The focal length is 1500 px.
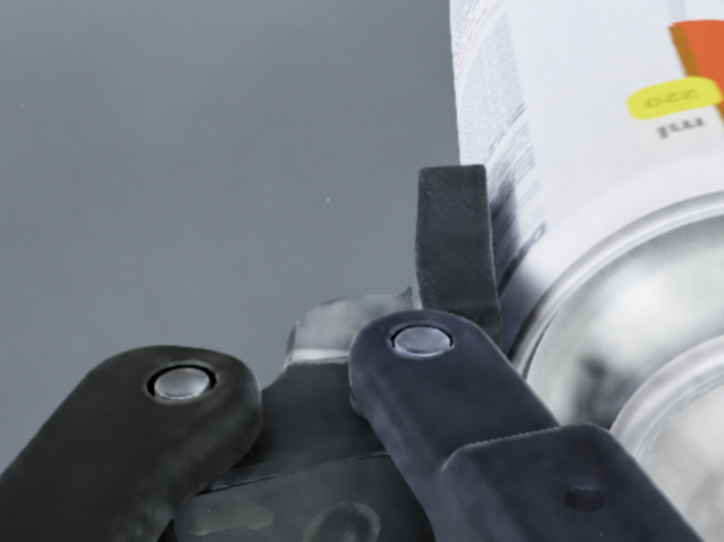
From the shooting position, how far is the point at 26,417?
427 mm

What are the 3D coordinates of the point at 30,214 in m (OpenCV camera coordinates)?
(-0.087, -0.015, 0.399)

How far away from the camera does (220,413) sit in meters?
0.11

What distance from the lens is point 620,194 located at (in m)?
0.14

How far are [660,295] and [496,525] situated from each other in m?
0.05

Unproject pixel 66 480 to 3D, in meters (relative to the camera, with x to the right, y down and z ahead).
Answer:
(-0.021, 0.015, 0.106)

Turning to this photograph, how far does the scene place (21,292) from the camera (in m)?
0.41

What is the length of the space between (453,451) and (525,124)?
70mm

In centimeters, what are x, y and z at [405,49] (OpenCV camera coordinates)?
(1.1, -5.6, 37.6)

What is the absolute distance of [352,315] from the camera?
0.452 feet

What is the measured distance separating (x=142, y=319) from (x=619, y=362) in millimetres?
289

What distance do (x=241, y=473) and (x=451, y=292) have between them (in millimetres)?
28

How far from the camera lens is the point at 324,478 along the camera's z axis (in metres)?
0.12

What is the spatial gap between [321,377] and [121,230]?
0.915 feet

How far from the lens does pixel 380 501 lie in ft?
0.40

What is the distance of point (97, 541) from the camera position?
0.327ft

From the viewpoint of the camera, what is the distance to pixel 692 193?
136 mm
